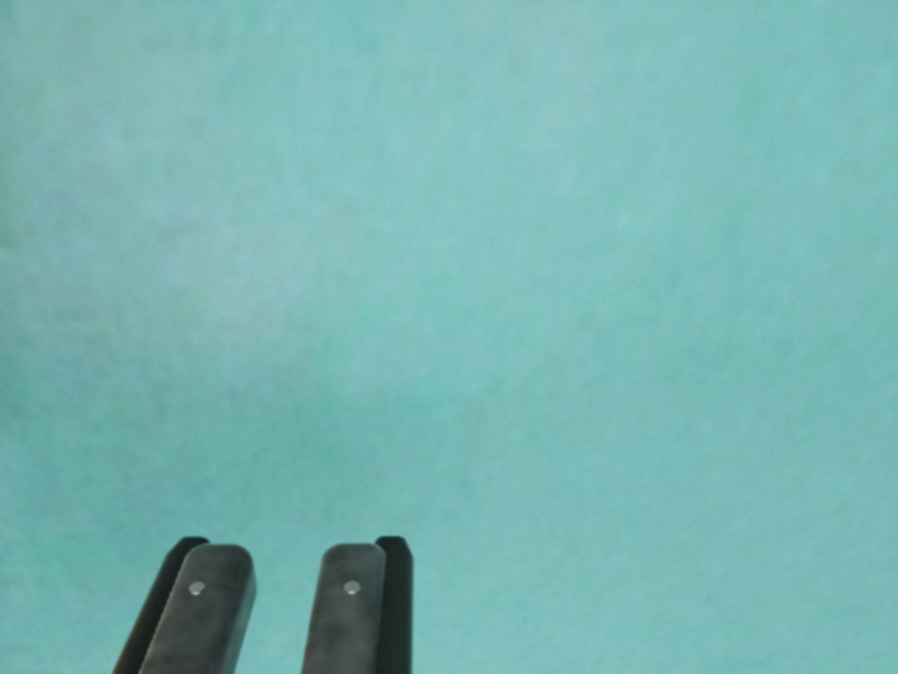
Pixel 727,582 is located 14.3 cm from the end effector's fingertips.
Projected onto the approach axis, the distance from the fingertips to pixel 303,431 comes to 7.1 cm.
Pixel 465,582 sits 10.7 cm from the gripper's fingertips.
